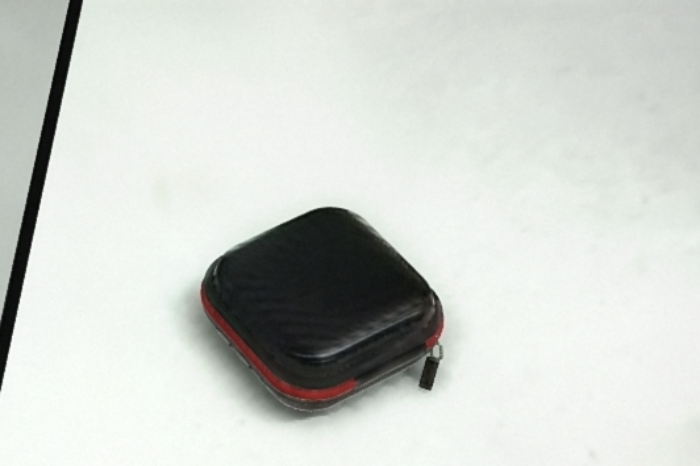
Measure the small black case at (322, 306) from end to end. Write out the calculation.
True size ≈ 7.2 cm
Opposite edges: (258, 234), (386, 378)
Apparent size = √((386 − 258)² + (378 − 234)²) = 193 px
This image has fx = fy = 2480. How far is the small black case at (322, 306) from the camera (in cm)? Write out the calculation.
Distance = focal length × true size ÷ apparent size = 2480 × 7.2 ÷ 193 = 92.5 cm
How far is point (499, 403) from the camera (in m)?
0.90
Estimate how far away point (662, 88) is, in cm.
101.3
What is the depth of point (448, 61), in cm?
101.8
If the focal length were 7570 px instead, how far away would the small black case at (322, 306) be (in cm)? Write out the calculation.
Distance = focal length × true size ÷ apparent size = 7570 × 7.2 ÷ 193 = 282.4 cm
